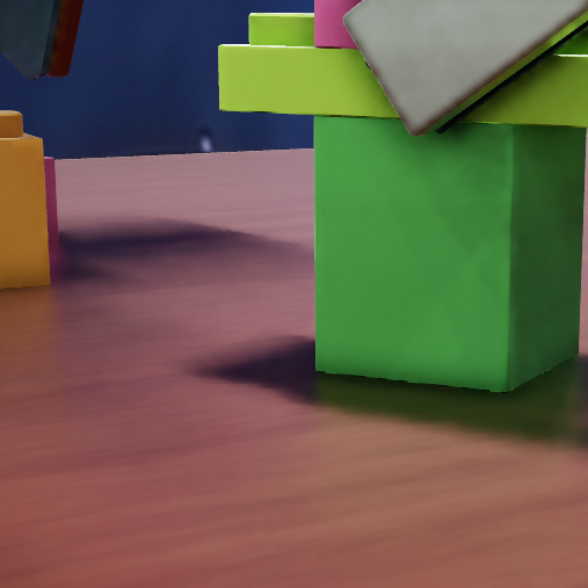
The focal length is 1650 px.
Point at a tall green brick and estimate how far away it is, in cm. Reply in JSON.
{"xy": [480, 205], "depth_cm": 23.5}
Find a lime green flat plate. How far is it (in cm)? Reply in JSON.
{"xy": [571, 91], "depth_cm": 22.6}
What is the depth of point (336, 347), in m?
0.25
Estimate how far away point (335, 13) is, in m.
0.24
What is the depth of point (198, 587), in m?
0.16
